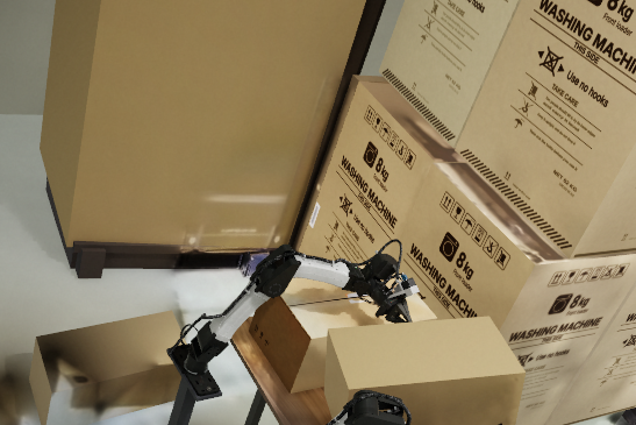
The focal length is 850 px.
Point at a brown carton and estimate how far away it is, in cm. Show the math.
Pixel: (76, 369)
Endpoints: (97, 325), (120, 415)
Size in pixels = √((120 - 97)² + (415 - 325)²) = 93 px
Real size ≈ 35.5 cm
Depth = focal length × real size / size in pixels = 850 × 35.5 / 93 = 324.5 cm
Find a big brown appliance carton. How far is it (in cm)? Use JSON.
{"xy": [341, 225], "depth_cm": 376.8}
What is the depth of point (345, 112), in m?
3.701
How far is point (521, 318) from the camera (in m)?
3.015
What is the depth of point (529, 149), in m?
3.054
